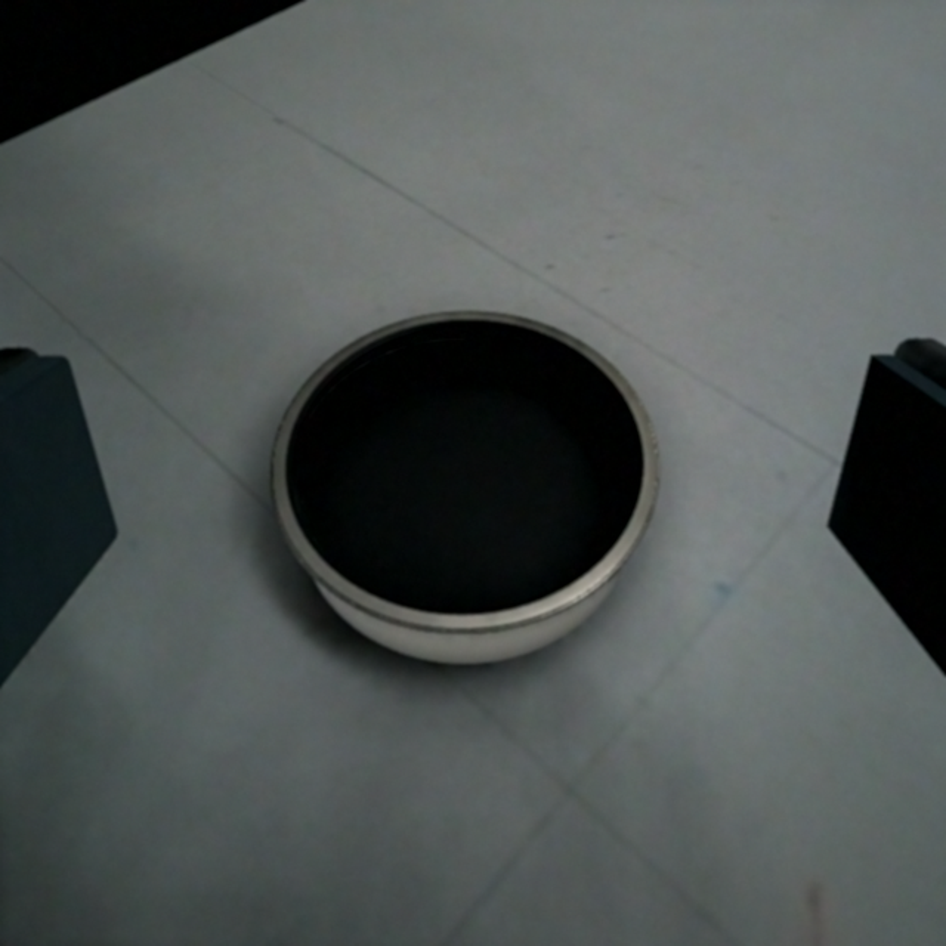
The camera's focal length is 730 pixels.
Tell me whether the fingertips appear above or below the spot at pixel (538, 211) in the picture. Below
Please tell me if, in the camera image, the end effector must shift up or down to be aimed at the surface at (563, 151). Up
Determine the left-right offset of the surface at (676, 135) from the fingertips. Right 2.5 inches
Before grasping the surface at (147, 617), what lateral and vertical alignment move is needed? Left 2.5 inches / down 2.3 inches
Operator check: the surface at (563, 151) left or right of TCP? Right
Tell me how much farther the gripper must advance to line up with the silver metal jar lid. 3.0 inches
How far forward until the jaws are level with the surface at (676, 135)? 7.2 inches
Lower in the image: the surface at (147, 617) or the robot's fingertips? The surface at (147, 617)
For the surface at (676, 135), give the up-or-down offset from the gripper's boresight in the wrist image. Up 0.7 inches
